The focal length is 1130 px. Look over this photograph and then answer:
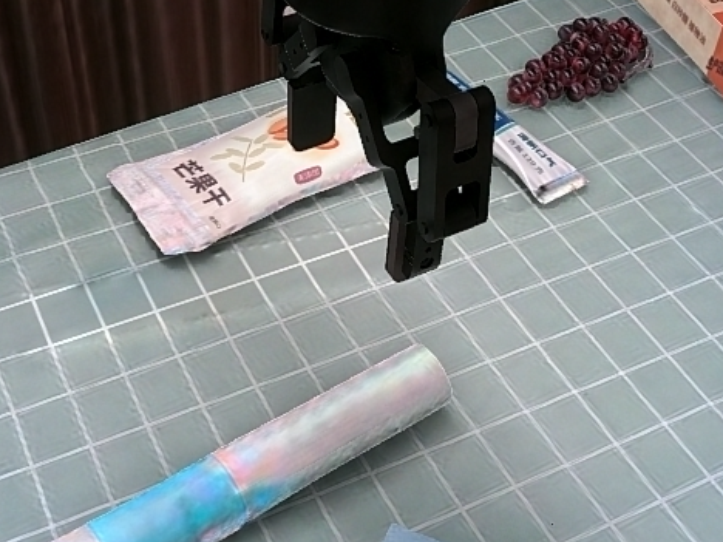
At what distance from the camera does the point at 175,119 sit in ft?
3.14

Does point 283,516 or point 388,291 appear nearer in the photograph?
point 283,516

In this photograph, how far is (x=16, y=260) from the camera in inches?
32.81

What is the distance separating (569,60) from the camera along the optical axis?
3.258ft

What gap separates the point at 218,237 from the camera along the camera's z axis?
0.84 meters

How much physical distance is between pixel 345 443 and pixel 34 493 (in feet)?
0.64

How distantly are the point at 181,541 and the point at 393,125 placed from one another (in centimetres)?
44.1

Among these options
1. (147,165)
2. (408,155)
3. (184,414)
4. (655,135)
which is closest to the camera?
(408,155)

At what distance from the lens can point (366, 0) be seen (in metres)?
0.38

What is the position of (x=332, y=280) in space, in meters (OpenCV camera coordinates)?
(-0.021, 0.007, 0.831)

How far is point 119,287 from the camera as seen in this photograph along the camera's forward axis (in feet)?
2.68

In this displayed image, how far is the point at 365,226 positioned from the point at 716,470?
0.31 meters

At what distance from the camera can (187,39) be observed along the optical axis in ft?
3.82

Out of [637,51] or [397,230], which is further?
[637,51]

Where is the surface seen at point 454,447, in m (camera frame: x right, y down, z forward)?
(0.060, 0.113, 0.732)

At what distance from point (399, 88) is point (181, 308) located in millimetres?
432

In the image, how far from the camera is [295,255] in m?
0.85

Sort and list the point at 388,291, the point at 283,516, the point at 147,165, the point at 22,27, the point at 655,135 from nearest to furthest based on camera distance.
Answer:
1. the point at 283,516
2. the point at 388,291
3. the point at 147,165
4. the point at 655,135
5. the point at 22,27

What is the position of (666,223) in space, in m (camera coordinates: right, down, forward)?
(0.237, -0.037, 0.888)

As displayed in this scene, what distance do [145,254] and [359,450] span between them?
0.810 ft

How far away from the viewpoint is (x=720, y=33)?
0.99 meters

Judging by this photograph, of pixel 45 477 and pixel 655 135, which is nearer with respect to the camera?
pixel 45 477

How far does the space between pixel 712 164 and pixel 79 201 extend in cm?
51.4
